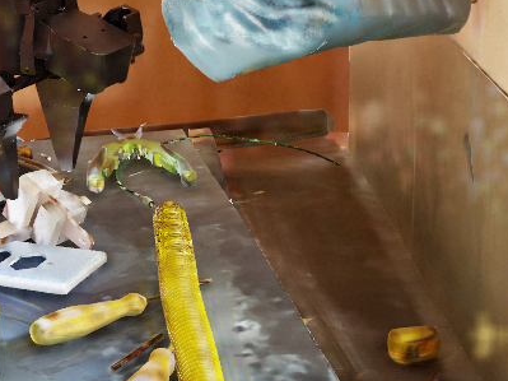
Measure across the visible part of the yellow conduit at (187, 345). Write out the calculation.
Real span: about 2.4 cm
Opposite edges: (173, 349), (213, 340)
Span in the image = sqrt((213 - 173)^2 + (349 - 340)^2) = 41 px
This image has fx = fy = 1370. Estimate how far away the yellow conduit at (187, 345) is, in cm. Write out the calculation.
Distance from the camera = focal length * real span / span in the image = 1370 * 2.4 / 41 = 80.2 cm
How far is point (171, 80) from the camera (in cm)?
160.0
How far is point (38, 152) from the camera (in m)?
1.232
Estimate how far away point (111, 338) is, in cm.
86.3
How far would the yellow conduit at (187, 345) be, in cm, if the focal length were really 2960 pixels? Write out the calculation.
Distance from the camera = focal length * real span / span in the image = 2960 * 2.4 / 41 = 173.3 cm
